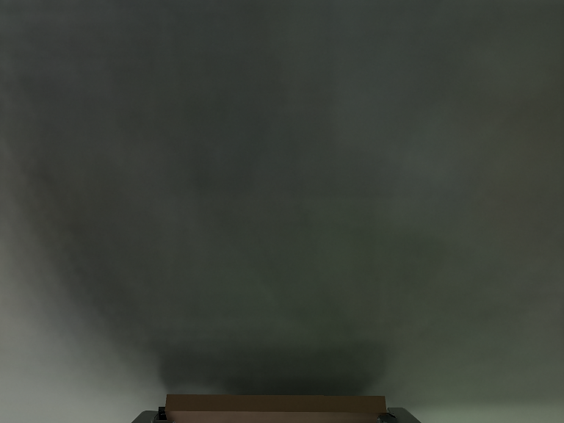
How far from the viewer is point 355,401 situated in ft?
0.293

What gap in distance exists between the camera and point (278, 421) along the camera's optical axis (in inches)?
3.56

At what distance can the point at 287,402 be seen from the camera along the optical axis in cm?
8.9

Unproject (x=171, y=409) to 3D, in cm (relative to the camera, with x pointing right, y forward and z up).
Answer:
(-1.5, 8.8, -2.7)

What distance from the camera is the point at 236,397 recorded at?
3.51 inches

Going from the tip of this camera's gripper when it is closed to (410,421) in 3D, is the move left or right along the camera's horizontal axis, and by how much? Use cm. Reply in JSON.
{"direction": "right", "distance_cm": 1.9}

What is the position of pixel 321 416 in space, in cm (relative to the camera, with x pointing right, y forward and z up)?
(0.5, 8.9, -2.8)

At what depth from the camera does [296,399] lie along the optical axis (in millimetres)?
89

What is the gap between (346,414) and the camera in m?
0.089

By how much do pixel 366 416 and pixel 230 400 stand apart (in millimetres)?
19

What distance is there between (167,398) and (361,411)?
0.087 feet

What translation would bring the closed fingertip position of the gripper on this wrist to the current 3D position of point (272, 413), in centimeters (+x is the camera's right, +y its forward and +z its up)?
(0.0, -0.7, 0.7)

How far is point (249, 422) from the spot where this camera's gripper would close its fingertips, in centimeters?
0.8

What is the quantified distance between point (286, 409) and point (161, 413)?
0.018 m

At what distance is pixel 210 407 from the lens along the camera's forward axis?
3.47 inches

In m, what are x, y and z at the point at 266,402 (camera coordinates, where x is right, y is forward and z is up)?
(-0.002, 0.089, -0.026)

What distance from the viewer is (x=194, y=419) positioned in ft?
0.295

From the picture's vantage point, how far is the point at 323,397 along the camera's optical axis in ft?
0.294
